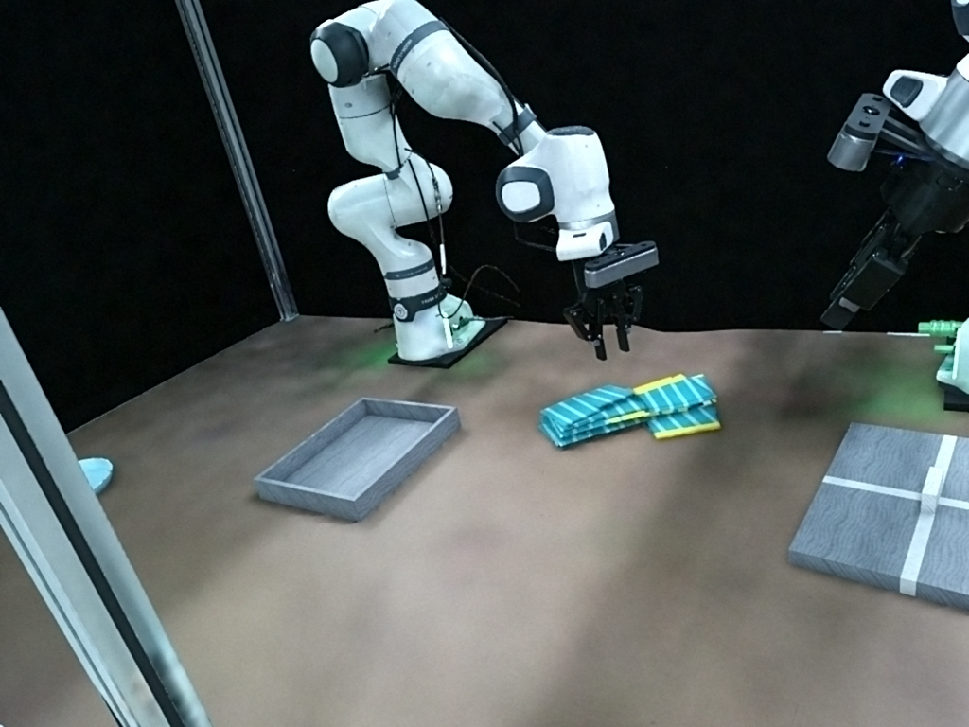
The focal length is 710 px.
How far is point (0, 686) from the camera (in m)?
0.887
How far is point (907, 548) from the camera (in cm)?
76.8
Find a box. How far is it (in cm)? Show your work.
Location: (368, 461)
Endpoints: (298, 507), (433, 405)
Span in pixels = sqrt((433 - 298)^2 + (507 - 405)^2) = 169 px
Actual span: about 29.9 cm
Depth = focal length * actual span / span in pixels = 710 * 29.9 / 169 = 125.6 cm
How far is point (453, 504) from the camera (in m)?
1.052
